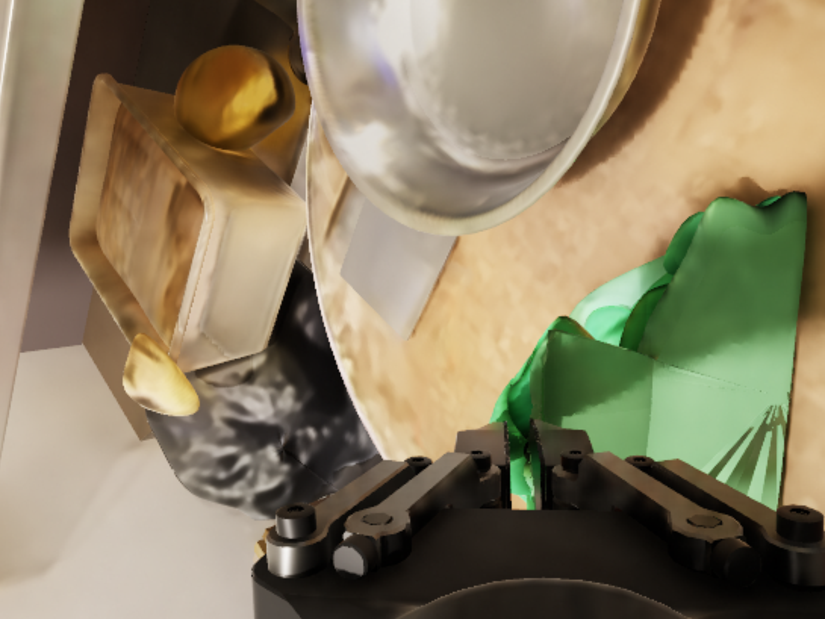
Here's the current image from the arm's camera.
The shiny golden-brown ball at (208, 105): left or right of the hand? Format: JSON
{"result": "left"}

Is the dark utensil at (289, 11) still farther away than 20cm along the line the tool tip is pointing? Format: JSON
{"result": true}

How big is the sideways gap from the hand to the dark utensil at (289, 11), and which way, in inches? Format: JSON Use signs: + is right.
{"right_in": -6.2}

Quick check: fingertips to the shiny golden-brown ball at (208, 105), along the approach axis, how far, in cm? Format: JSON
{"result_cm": 32.6}

